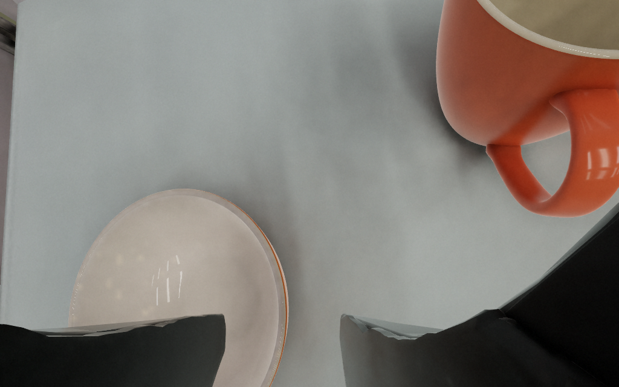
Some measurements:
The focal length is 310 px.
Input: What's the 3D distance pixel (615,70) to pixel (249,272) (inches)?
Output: 7.0
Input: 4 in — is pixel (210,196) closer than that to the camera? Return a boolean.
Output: False
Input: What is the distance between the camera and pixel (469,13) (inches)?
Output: 3.7
